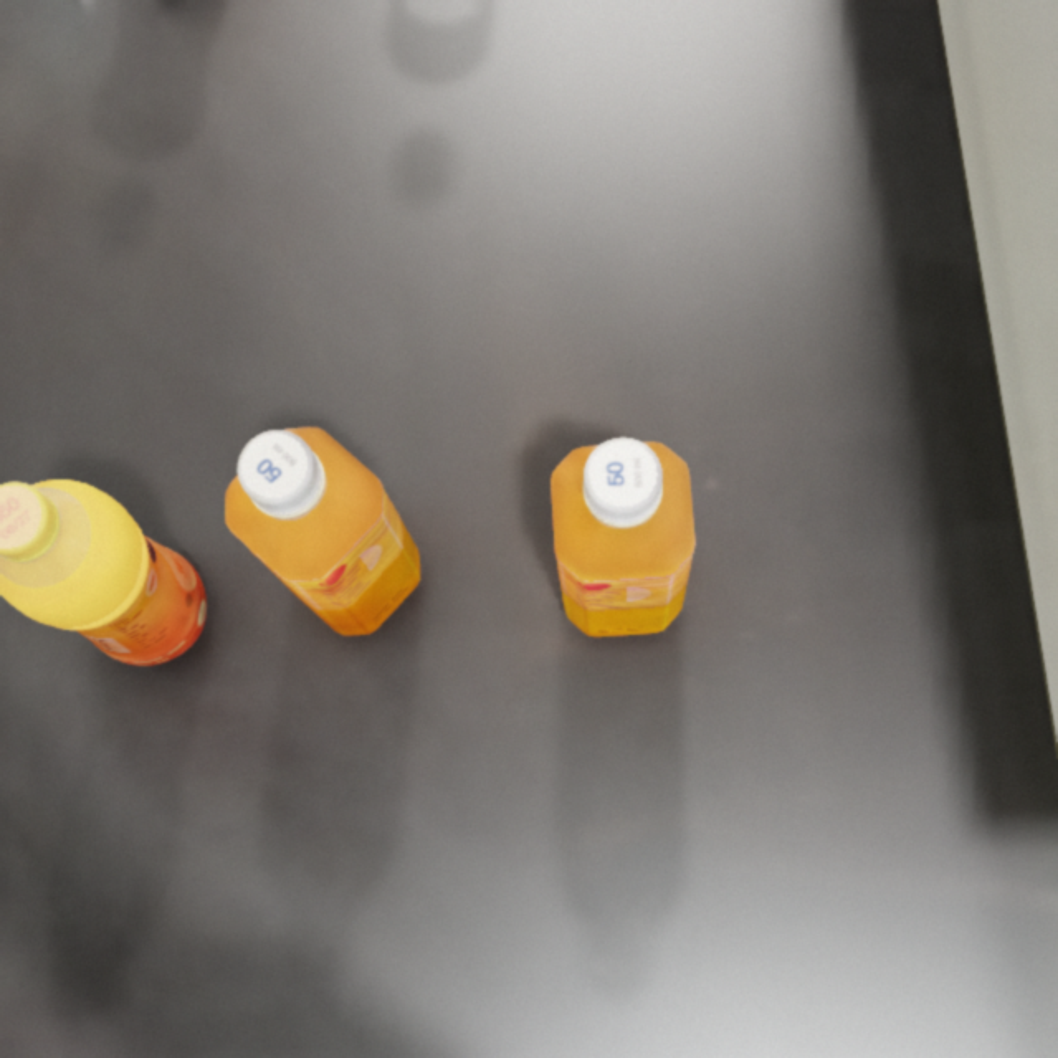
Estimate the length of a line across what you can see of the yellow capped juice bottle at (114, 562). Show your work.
Physical size ≈ 5.9 cm
Edge pixels: (80, 633), (135, 520)
Apparent size = √((135 − 80)² + (633 − 520)²) = 126 px
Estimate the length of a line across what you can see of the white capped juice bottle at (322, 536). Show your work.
Physical size ≈ 6.3 cm
Edge pixels: (279, 580), (380, 479)
Apparent size = √((380 − 279)² + (580 − 479)²) = 143 px
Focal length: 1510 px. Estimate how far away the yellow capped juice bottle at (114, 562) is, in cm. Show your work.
Depth = focal length × physical size / apparent size = 1510 × 5.9 / 126 = 70.7 cm
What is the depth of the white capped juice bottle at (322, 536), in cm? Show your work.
Depth = focal length × physical size / apparent size = 1510 × 6.3 / 143 = 66.5 cm
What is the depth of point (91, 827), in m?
0.797
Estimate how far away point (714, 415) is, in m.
0.833
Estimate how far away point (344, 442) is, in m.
0.842
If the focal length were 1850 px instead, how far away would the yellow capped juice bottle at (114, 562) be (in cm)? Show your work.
Depth = focal length × physical size / apparent size = 1850 × 5.9 / 126 = 86.6 cm
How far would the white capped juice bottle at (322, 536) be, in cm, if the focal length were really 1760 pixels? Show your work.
Depth = focal length × physical size / apparent size = 1760 × 6.3 / 143 = 77.5 cm
